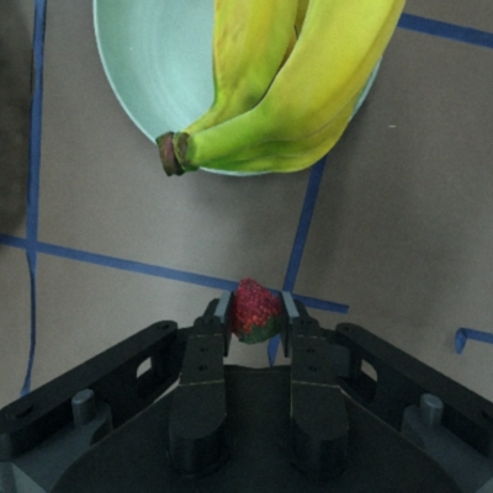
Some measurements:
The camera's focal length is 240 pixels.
How much is the width of the red strawberry located at column 253, row 302 (inches)?
I'd say 1.1 in.

What's the distance to the red strawberry located at column 253, row 302 from the camera position (inches)?
About 5.3 in.

